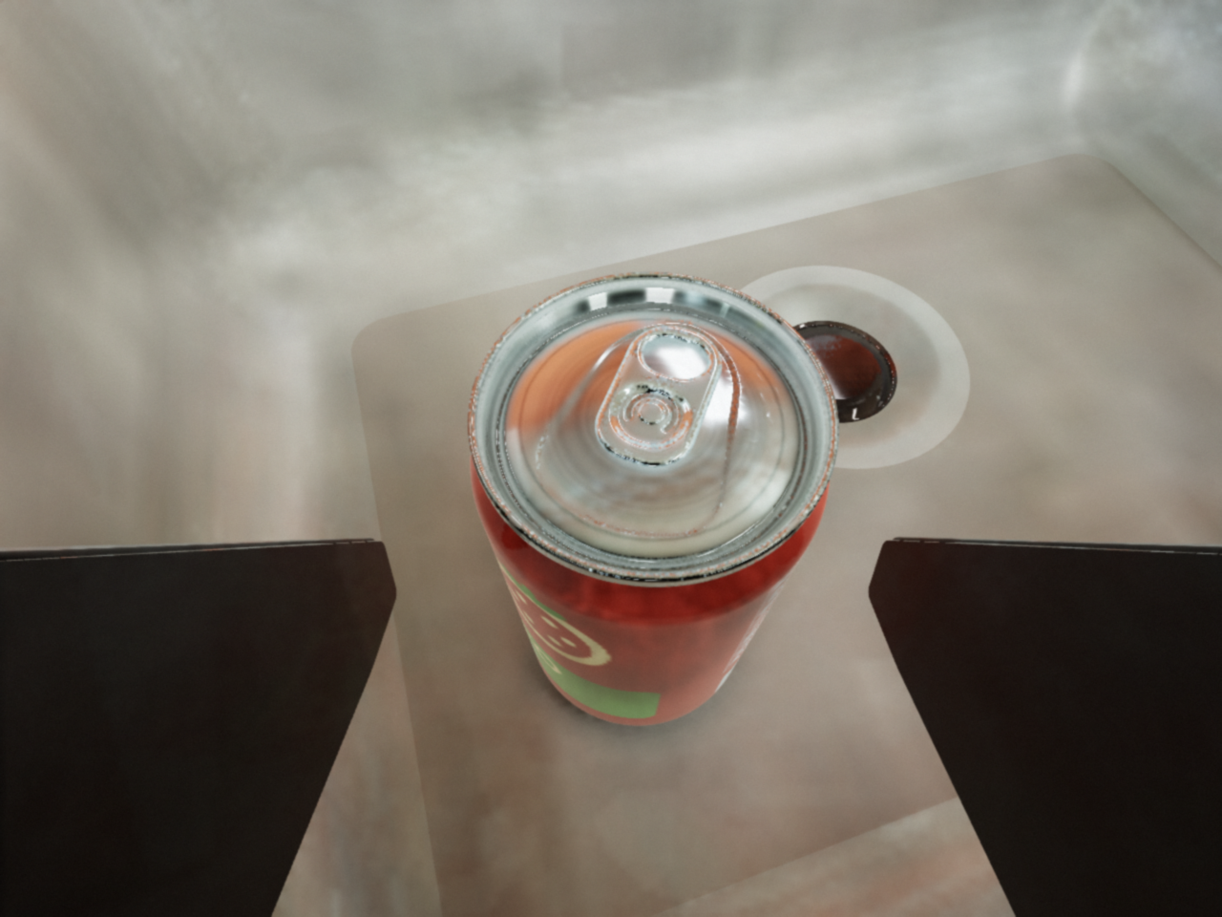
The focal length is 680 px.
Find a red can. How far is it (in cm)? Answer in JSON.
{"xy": [688, 469], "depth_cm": 9.7}
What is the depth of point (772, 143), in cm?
27.4
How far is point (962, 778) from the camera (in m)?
0.080
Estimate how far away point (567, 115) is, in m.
0.249
